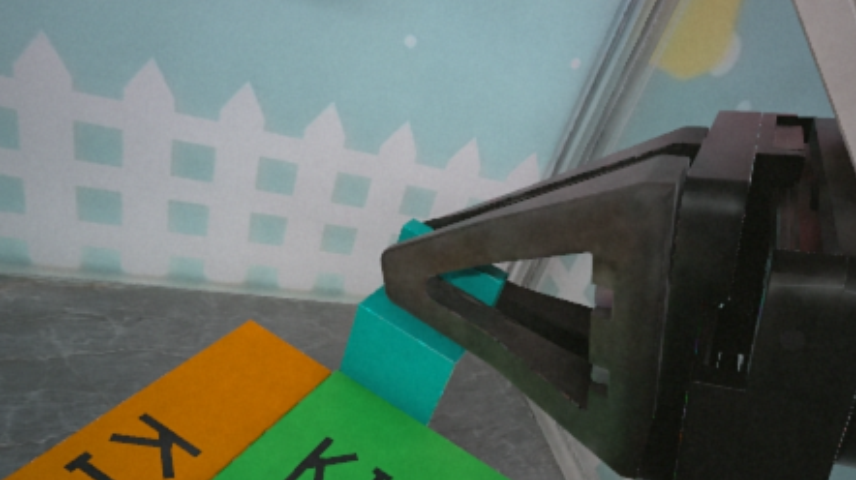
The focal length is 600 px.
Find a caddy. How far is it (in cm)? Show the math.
Position in the image: (405, 366)
Edges: (352, 323), (447, 383)
Apparent size = √((447 - 352)² + (383 - 323)²) = 112 px
Real size ≈ 3.0 cm
Distance from the camera = focal length × real size / apparent size = 600 × 3.0 / 112 = 16.1 cm
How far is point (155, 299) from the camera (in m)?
0.45
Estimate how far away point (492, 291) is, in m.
0.15
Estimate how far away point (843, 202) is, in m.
0.09
